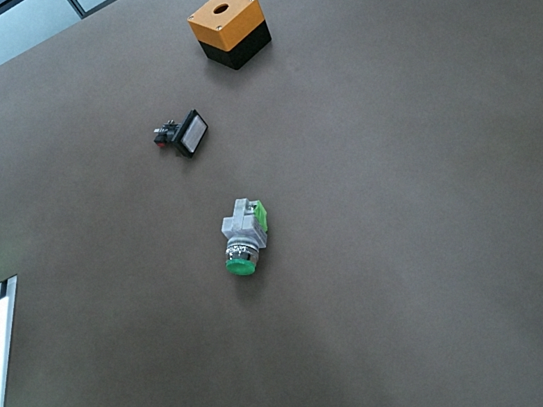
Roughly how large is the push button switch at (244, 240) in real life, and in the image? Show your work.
Real size ≈ 6.8 cm
Opposite edges: (244, 198), (244, 274)
Size in pixels = 274 - 198 = 76 px
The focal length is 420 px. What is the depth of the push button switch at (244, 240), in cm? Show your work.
Distance = focal length × real size / size in pixels = 420 × 6.8 / 76 = 37.6 cm
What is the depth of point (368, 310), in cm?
32.7
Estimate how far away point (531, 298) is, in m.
0.292
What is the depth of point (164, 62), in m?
0.658
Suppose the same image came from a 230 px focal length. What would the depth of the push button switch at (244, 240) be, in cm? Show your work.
Distance = focal length × real size / size in pixels = 230 × 6.8 / 76 = 20.6 cm
